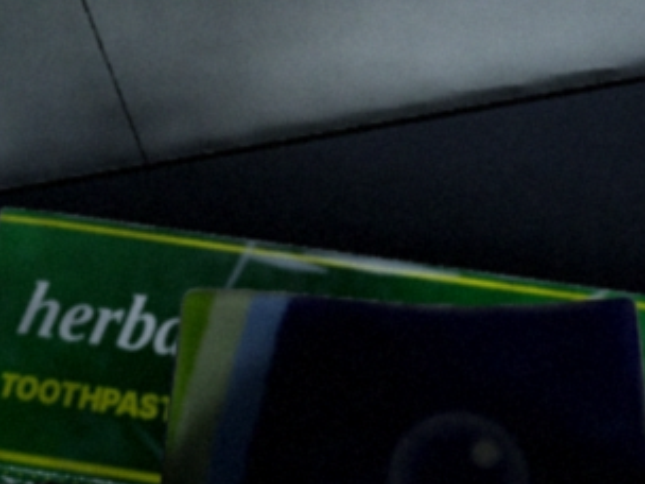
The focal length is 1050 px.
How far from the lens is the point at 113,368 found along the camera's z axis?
7.83 inches

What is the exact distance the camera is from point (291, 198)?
0.819ft

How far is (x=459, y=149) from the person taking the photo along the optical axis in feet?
0.83

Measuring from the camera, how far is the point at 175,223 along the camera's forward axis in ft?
0.81

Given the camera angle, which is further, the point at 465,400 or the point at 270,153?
the point at 270,153

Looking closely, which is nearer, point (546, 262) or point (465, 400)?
point (465, 400)

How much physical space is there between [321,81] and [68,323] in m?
0.10

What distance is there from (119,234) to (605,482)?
0.15 m

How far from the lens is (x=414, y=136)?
0.837 feet

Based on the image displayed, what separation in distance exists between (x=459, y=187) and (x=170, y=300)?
8.1cm

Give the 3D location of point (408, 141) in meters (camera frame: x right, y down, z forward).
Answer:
(0.021, -0.025, 0.255)

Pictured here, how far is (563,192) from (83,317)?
0.380 ft

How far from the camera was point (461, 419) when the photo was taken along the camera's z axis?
7.6cm

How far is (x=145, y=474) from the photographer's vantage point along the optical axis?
0.19 metres

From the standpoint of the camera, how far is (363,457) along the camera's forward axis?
7.5 cm

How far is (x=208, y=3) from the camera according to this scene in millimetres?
227

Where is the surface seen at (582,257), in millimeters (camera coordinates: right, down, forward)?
(60, 4, 242)

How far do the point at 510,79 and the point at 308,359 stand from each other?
0.717ft

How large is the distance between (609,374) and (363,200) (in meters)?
0.17

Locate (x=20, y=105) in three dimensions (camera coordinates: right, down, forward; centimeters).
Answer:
(-7.2, -3.3, 24.9)
